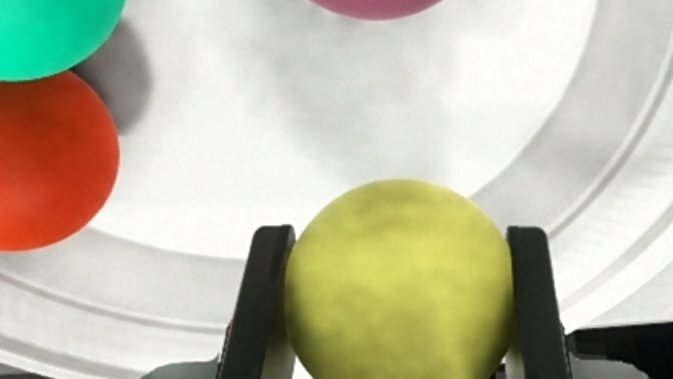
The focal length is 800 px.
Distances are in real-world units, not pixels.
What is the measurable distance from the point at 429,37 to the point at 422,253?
0.06 metres

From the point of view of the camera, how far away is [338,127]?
7.19 inches

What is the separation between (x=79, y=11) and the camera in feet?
0.44

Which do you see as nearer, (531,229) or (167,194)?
(531,229)

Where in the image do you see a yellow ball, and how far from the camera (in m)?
[410, 307], 0.115 m

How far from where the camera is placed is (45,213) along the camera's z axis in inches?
6.20

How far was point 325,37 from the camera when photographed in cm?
16.8

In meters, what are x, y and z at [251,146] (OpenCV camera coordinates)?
(-0.019, -0.010, 0.189)

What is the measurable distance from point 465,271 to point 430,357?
14 millimetres

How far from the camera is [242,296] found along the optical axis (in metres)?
0.12

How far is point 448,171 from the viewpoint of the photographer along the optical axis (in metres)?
0.19

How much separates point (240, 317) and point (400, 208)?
2.9cm

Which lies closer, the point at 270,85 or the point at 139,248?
the point at 270,85

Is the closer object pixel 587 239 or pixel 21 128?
pixel 21 128

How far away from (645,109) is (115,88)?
11.3cm

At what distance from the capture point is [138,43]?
0.17 m

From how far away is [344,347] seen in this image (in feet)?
0.39

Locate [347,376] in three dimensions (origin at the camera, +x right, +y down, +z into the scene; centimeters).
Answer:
(0.2, 2.8, 12.0)
